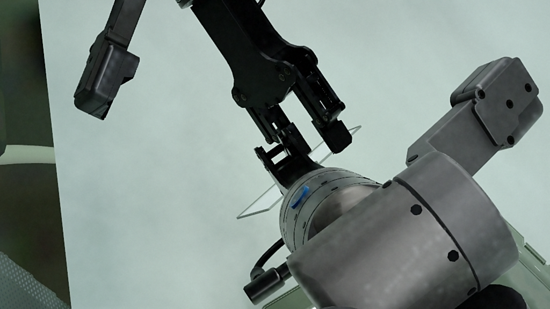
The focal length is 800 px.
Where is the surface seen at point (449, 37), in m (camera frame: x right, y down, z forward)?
(0.195, -0.131, 0.888)

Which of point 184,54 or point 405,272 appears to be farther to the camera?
point 184,54

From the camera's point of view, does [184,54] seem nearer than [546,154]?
No

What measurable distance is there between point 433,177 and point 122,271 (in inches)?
17.62

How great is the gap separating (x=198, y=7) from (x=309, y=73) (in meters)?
0.097

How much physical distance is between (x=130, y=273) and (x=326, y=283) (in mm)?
431

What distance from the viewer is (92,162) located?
0.779 metres

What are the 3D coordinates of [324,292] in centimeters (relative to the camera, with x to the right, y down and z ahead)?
(1.8, 5.1, 29.6)

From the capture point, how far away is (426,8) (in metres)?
0.920

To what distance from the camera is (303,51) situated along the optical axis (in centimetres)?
57.4

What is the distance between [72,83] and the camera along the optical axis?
2.783ft

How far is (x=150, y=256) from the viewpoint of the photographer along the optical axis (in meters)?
0.709

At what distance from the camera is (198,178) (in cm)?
76.5

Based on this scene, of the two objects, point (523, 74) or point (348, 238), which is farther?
point (523, 74)

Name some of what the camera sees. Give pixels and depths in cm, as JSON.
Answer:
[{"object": "long clear divider", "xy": [274, 196], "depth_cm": 57.9}]

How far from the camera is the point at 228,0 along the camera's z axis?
22.50 inches

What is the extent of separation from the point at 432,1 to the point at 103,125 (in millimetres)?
405

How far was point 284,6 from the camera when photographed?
92.5 centimetres
